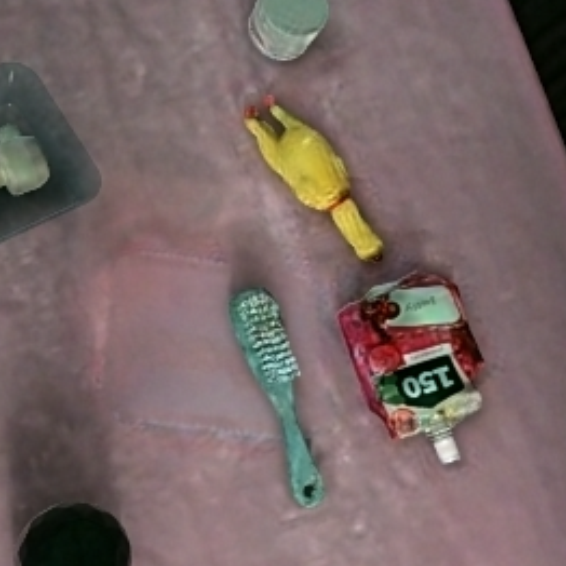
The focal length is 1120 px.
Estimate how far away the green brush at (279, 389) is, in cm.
81.6
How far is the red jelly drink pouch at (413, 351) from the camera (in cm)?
83.3
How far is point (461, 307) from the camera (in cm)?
85.5
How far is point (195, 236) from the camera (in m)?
0.826
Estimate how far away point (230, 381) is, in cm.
81.5
